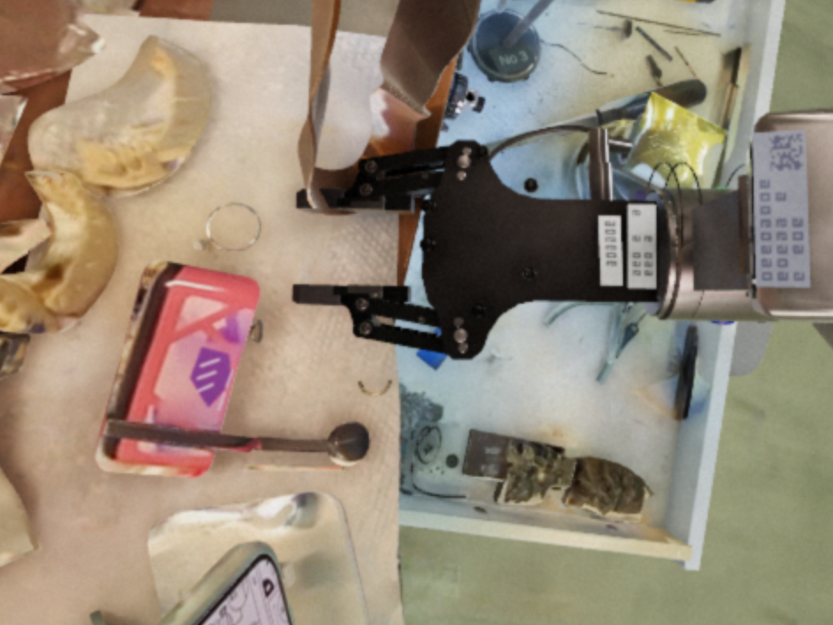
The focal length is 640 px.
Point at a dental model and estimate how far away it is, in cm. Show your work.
Location: (103, 133)
Edges: (68, 172), (206, 70)
Apparent size = √((206 − 68)² + (172 − 70)²) = 172 px
Physical size ≈ 6.9 cm
Distance = focal length × physical size ÷ apparent size = 640 × 6.9 ÷ 172 = 25.7 cm
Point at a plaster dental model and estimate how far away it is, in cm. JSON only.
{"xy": [89, 263], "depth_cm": 26.3}
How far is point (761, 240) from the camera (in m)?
0.138
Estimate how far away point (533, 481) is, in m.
0.576
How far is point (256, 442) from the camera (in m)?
0.257
